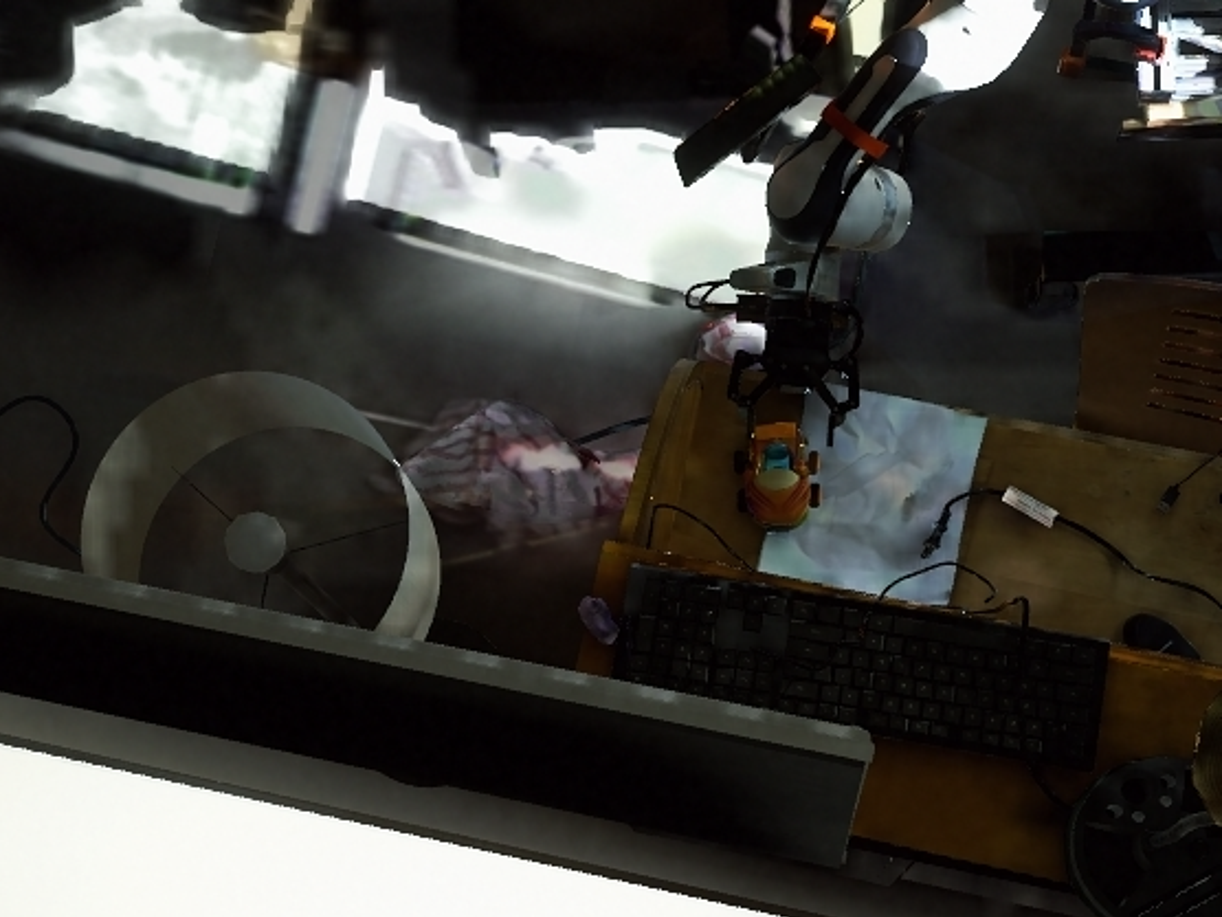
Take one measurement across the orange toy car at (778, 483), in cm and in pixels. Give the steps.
Actual size ≈ 12.4 cm
Opposite edges: (772, 424), (783, 532)
Size in pixels = √((783 − 772)² + (532 − 424)²) = 109 px
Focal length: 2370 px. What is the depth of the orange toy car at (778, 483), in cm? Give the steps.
Depth = focal length × actual size ÷ size in pixels = 2370 × 12.4 ÷ 109 = 269.6 cm
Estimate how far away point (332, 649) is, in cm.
149.8
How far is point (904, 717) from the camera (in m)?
2.240
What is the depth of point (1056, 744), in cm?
222.2
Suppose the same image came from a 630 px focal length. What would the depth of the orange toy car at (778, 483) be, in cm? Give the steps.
Depth = focal length × actual size ÷ size in pixels = 630 × 12.4 ÷ 109 = 71.7 cm
